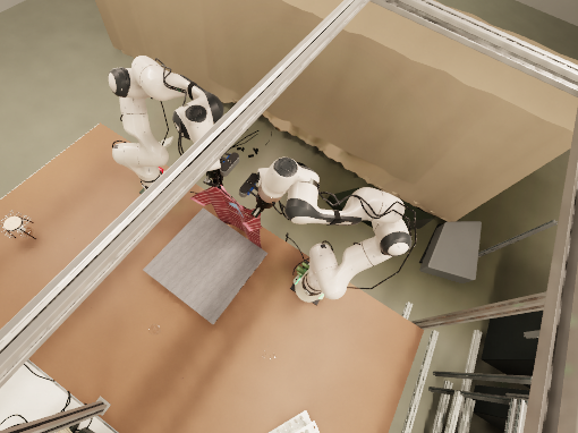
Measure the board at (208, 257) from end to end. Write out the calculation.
Real size ≈ 46.1 cm
Edges: (177, 297), (231, 228)
Apparent size = √((231 − 177)² + (297 − 228)²) = 88 px
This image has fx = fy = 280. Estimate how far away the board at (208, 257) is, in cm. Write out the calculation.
Depth = focal length × real size ÷ apparent size = 280 × 46.1 ÷ 88 = 146.7 cm
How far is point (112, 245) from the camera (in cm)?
27.1
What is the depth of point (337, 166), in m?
2.847
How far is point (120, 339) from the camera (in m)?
1.342
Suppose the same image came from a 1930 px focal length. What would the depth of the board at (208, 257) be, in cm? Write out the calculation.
Depth = focal length × real size ÷ apparent size = 1930 × 46.1 ÷ 88 = 1011.1 cm
